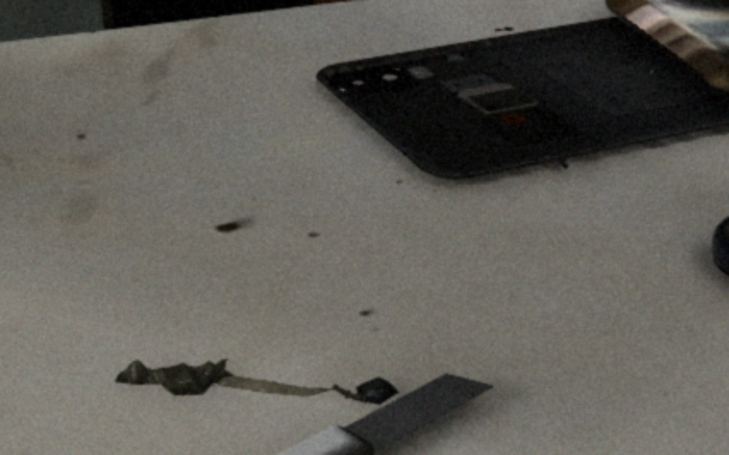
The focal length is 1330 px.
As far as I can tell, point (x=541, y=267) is 27.3 cm from the camera.
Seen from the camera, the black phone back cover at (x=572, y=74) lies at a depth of 36.0 cm.
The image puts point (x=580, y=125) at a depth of 33.2 cm.
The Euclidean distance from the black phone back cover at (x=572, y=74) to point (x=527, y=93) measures 1.8 cm.
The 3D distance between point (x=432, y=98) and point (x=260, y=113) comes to 4.5 cm.
